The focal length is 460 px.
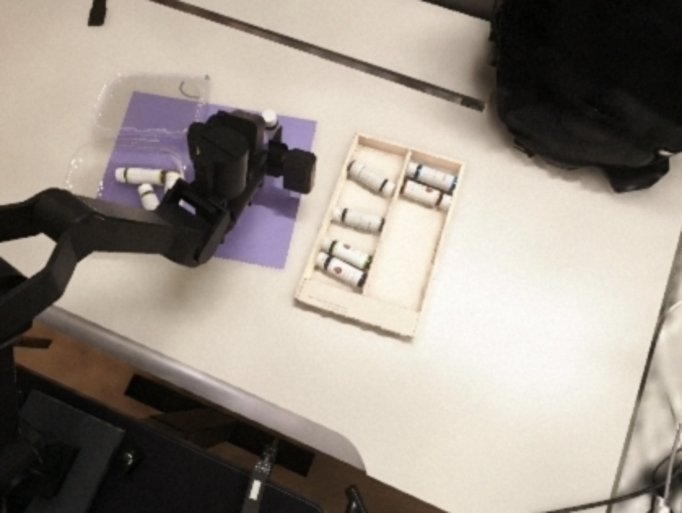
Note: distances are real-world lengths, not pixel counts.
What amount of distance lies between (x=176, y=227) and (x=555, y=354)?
54.4 cm

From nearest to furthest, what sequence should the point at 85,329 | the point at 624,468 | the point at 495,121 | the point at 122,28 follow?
the point at 624,468 → the point at 85,329 → the point at 495,121 → the point at 122,28

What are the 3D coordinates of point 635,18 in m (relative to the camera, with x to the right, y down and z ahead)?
(0.356, -0.287, 0.587)

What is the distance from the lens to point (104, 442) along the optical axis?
569 mm

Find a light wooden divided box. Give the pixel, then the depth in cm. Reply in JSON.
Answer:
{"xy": [412, 220], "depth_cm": 72.0}

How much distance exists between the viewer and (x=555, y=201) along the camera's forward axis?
731mm

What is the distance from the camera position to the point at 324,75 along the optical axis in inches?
31.36

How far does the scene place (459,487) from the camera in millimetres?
615

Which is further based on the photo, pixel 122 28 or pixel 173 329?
pixel 122 28

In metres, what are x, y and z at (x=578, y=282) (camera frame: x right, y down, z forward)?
(0.351, 0.040, 0.695)

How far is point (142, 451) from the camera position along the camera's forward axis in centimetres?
57.1

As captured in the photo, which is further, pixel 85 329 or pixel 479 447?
pixel 85 329

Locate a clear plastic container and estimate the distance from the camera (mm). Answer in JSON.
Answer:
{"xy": [176, 95], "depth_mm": 770}

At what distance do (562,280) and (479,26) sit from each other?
45.9 cm

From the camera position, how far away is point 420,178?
0.722 meters

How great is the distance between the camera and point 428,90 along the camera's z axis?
0.913m

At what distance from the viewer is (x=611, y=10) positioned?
60.2 centimetres

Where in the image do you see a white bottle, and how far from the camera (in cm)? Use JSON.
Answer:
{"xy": [432, 175], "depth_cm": 71.6}

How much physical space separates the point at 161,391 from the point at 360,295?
0.890 m

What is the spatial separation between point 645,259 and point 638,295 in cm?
5.7
